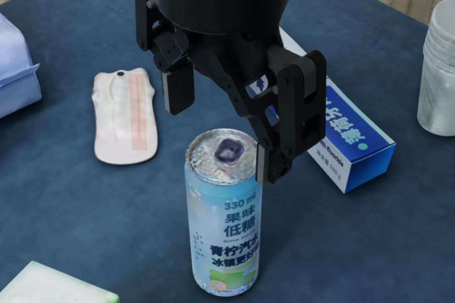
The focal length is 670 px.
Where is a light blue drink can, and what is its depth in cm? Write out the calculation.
Pixel: (209, 164)
Edges: (188, 215), (261, 209)
Span in the image = sqrt((261 - 188)^2 + (215 - 209)^2) = 73 px
Physical span ≈ 5.4 cm
Depth = focal length * physical span / span in the image = 670 * 5.4 / 73 = 49.6 cm
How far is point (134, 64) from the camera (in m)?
0.775
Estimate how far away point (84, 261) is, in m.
0.597
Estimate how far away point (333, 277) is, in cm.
56.5
